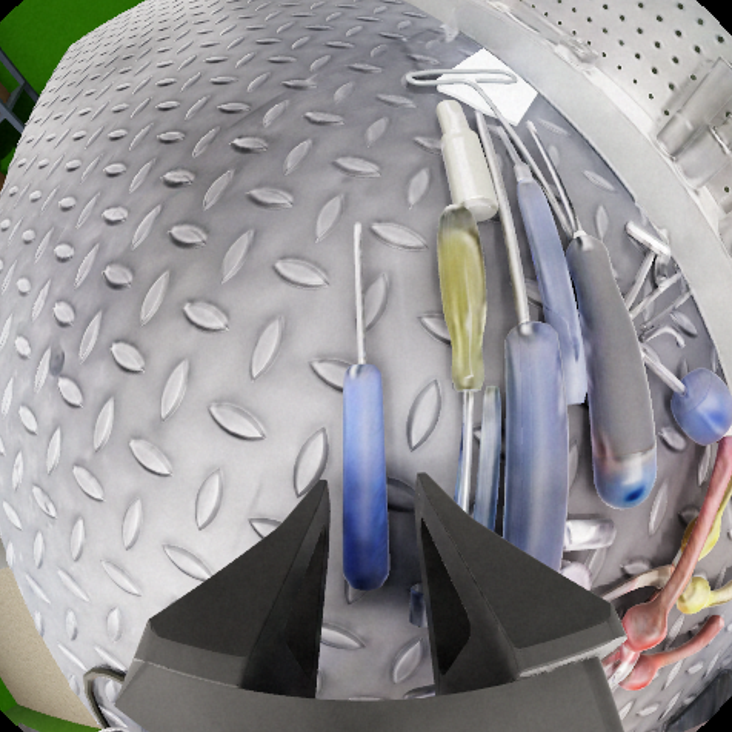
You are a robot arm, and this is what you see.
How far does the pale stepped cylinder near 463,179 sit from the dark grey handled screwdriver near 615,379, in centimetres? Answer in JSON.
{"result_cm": 10.2}

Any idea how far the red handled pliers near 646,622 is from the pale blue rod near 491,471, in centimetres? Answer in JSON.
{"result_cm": 11.0}

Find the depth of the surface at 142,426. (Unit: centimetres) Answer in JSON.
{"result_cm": 12.7}

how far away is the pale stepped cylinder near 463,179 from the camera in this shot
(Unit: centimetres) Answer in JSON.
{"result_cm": 12.8}

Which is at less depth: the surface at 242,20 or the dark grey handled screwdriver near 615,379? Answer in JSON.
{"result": "dark grey handled screwdriver near 615,379"}

